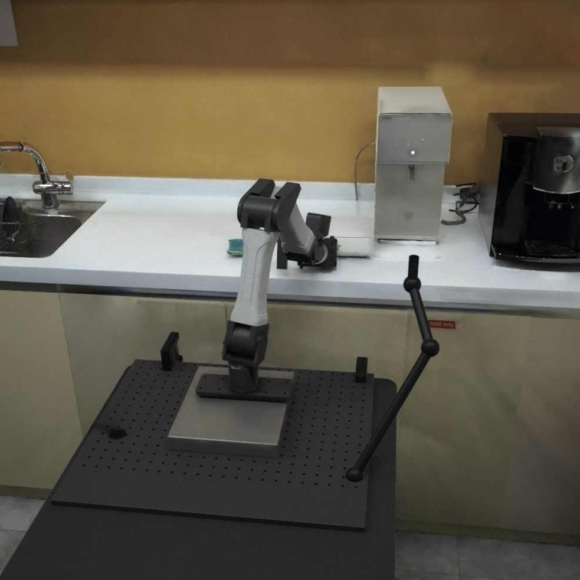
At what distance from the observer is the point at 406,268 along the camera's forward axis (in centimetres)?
193.0

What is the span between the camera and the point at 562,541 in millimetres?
2203

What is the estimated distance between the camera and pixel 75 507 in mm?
1351

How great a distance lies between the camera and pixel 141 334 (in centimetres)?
203.7

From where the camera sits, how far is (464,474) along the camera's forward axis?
6.899ft

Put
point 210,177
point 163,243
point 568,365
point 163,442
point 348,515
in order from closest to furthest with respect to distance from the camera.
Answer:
1. point 348,515
2. point 163,442
3. point 568,365
4. point 163,243
5. point 210,177

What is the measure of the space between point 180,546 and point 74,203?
1.479 meters

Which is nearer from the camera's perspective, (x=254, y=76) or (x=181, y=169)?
(x=254, y=76)

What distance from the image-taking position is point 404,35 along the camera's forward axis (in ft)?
7.140

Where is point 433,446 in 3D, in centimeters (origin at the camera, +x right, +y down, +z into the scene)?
(40.0, 43.8, 207.5)

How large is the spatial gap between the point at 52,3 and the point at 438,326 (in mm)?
1515

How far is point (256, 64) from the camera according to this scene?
89.41 inches

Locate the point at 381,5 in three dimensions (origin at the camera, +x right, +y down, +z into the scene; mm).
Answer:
(264, -821, 2149)

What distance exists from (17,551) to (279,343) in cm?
90.3

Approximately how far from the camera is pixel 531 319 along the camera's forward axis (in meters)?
1.860

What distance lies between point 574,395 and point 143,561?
1224 millimetres

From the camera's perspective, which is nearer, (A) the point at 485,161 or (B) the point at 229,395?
(B) the point at 229,395
